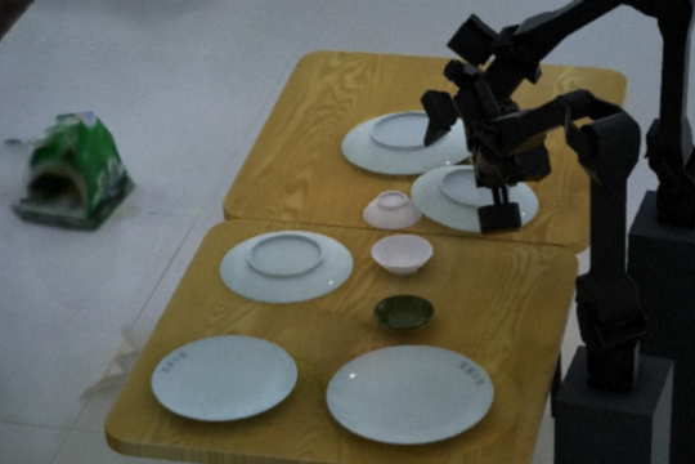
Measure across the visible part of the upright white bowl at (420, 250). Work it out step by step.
Physical size ≈ 9.2 cm
Edges: (372, 254), (432, 254)
Apparent size = 432 - 372 = 60 px
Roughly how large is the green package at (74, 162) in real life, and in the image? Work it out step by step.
Physical size ≈ 25.4 cm
Edges: (30, 211), (106, 129)
Apparent size = √((106 - 30)² + (211 - 129)²) = 112 px
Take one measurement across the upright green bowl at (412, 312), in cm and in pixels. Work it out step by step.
Physical size ≈ 8.9 cm
Edges: (373, 314), (433, 314)
Apparent size = 433 - 373 = 60 px
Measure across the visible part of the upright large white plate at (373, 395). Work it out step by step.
Physical size ≈ 23.1 cm
Edges: (326, 395), (492, 395)
Apparent size = 492 - 326 = 166 px
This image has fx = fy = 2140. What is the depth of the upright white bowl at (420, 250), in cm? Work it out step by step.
Depth = focal length · physical size / apparent size = 2140 · 9.2 / 60 = 328.1 cm
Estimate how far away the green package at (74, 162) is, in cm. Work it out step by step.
Depth = focal length · physical size / apparent size = 2140 · 25.4 / 112 = 485.3 cm
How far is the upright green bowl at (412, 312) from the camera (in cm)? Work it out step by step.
Depth = focal length · physical size / apparent size = 2140 · 8.9 / 60 = 317.4 cm
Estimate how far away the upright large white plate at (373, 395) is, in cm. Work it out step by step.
Depth = focal length · physical size / apparent size = 2140 · 23.1 / 166 = 297.8 cm
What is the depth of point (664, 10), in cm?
317.3
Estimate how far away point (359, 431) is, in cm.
290.1
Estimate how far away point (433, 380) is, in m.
3.02
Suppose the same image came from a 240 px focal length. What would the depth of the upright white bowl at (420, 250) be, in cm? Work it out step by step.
Depth = focal length · physical size / apparent size = 240 · 9.2 / 60 = 36.8 cm
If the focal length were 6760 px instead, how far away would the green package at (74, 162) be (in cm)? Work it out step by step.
Depth = focal length · physical size / apparent size = 6760 · 25.4 / 112 = 1533.1 cm
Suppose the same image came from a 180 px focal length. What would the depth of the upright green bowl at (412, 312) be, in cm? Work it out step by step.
Depth = focal length · physical size / apparent size = 180 · 8.9 / 60 = 26.7 cm
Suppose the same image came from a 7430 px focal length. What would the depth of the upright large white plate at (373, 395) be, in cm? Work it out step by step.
Depth = focal length · physical size / apparent size = 7430 · 23.1 / 166 = 1033.9 cm
